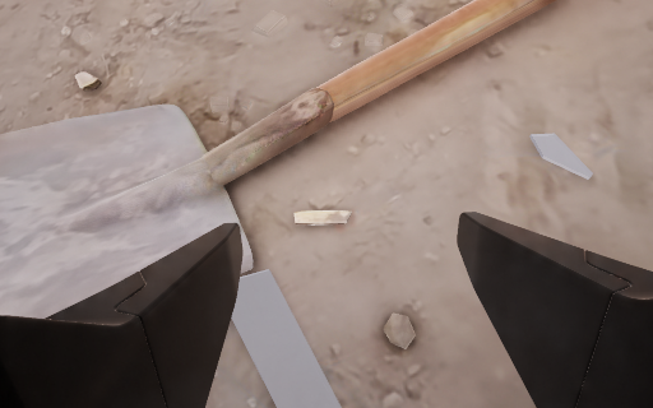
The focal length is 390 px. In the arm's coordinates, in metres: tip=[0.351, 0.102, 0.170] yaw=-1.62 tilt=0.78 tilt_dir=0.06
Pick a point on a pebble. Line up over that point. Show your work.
Pebble: at (398, 330)
Where the gripper would land: (364, 309)
Error right in the picture ≈ 0.027 m
Error up in the picture ≈ -0.020 m
Picture right, in the arm's axes = (cos(yaw), sin(yaw)) = (cos(-1.62), sin(-1.62)) = (-0.049, -0.999)
Picture up, in the arm's axes = (-sin(yaw), cos(yaw)) = (0.999, -0.049)
Move = error right × picture right + error up × picture up = 0.027 × (-0.049, -0.999) + (-0.020) × (0.999, -0.049) = (-0.021, -0.026) m
New position = tip + move = (0.351, 0.102) + (-0.021, -0.026) = (0.330, 0.076) m
Distance to move = √((-0.021)² + (-0.026)²) = 0.033 m
Lined up already (within 0.02 m)? 0.033 ≥ 0.02, so no
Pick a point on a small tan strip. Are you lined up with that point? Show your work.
Small tan strip: at (300, 221)
Where the gripper would land: (364, 309)
Error right in the picture ≈ -0.055 m
Error up in the picture ≈ 0.086 m
Picture right, in the arm's axes = (cos(yaw), sin(yaw)) = (cos(-1.62), sin(-1.62)) = (-0.049, -0.999)
Picture up, in the arm's axes = (-sin(yaw), cos(yaw)) = (0.999, -0.049)
Move = error right × picture right + error up × picture up = -0.055 × (-0.049, -0.999) + 0.086 × (0.999, -0.049) = (0.089, 0.051) m
New position = tip + move = (0.351, 0.102) + (0.089, 0.051) = (0.440, 0.153) m
Distance to move = √(0.089² + 0.051²) = 0.103 m
Lined up (within 0.02 m)? 0.103 ≥ 0.02, so no
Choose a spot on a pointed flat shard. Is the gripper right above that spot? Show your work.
Pointed flat shard: at (557, 149)
Where the gripper would land: (364, 309)
Error right in the picture ≈ 0.197 m
Error up in the picture ≈ 0.137 m
Picture right, in the arm's axes = (cos(yaw), sin(yaw)) = (cos(-1.62), sin(-1.62)) = (-0.049, -0.999)
Picture up, in the arm's axes = (-sin(yaw), cos(yaw)) = (0.999, -0.049)
Move = error right × picture right + error up × picture up = 0.197 × (-0.049, -0.999) + 0.137 × (0.999, -0.049) = (0.127, -0.204) m
New position = tip + move = (0.351, 0.102) + (0.127, -0.204) = (0.478, -0.102) m
Distance to move = √(0.127² + (-0.204)²) = 0.240 m
Lined up (within 0.02 m)? 0.240 ≥ 0.02, so no
